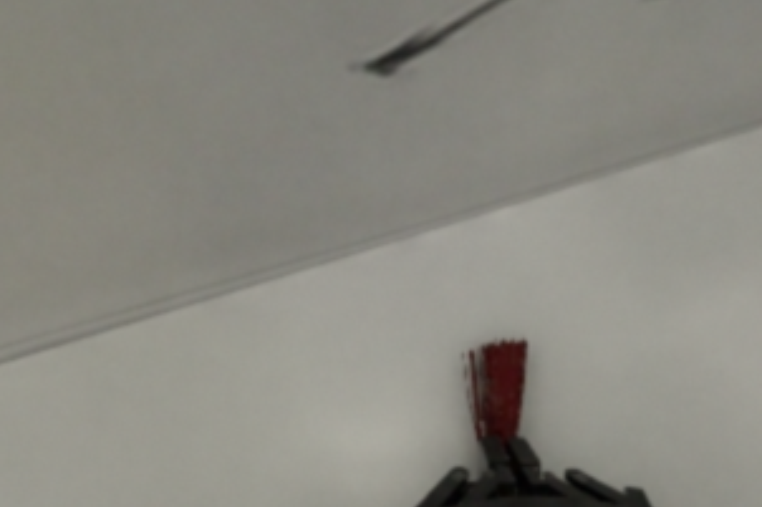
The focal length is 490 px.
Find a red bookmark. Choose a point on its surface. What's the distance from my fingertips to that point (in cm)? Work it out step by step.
Where the fingertips would meet: at (500, 458), depth ≈ 18.8 cm
Red bookmark: at (498, 407), depth ≈ 19.5 cm
Ahead = object depth - fingertip depth = 19.5 - 18.8 = 0.7 cm
Right of the fingertips ≈ 0.1 cm
Down from the fingertips ≈ -1.7 cm
Straight-line distance = sqrt(ahead^2 + right^2 + down^2) = sqrt(0.7^2 + 0.1^2 + (-1.7)^2) = 1.8 cm
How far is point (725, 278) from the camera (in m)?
0.242
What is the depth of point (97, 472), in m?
0.187
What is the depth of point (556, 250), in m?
0.250
